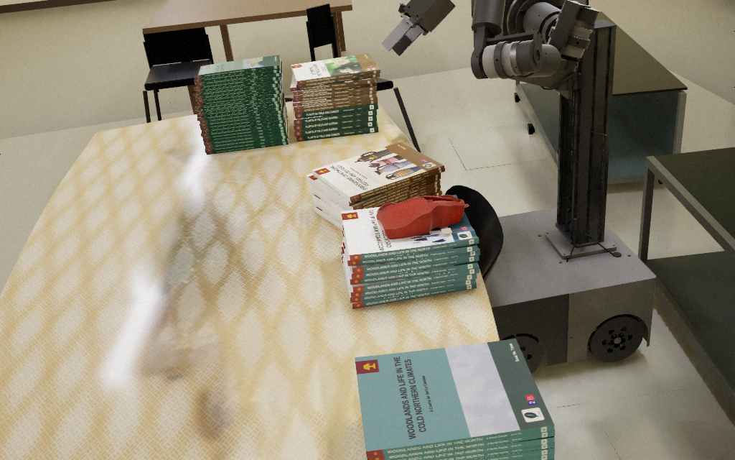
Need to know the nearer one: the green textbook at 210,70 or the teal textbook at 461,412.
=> the teal textbook
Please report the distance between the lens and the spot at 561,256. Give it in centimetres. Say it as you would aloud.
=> two hundred forty-seven centimetres
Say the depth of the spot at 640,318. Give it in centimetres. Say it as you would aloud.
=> two hundred forty-eight centimetres
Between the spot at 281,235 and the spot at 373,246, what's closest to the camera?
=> the spot at 373,246
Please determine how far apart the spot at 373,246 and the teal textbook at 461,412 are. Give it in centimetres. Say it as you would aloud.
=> fifty-three centimetres
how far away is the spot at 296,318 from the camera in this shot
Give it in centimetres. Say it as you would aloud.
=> one hundred fifty-nine centimetres
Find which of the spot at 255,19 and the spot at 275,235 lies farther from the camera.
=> the spot at 255,19
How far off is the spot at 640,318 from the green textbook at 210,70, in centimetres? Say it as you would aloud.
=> one hundred sixty-five centimetres
